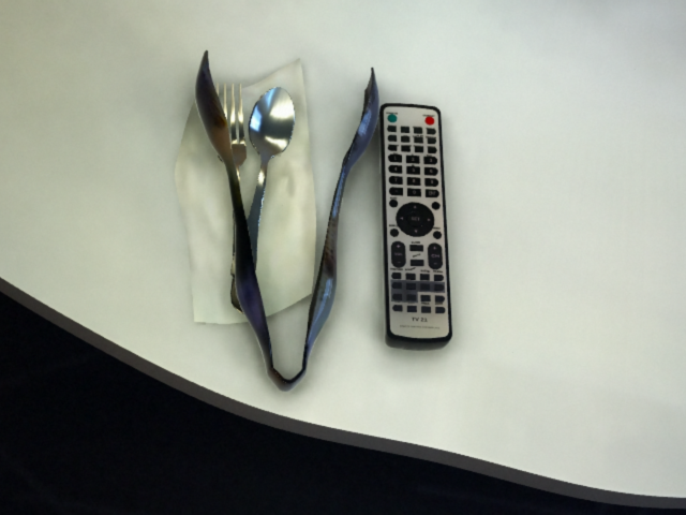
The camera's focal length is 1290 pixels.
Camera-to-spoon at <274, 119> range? Roughly 1.016 m.
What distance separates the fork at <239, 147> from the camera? Roughly 1.004 m.
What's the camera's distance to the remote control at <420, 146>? Roughly 1.004 m.
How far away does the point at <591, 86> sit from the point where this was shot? Its depth is about 1.078 m.
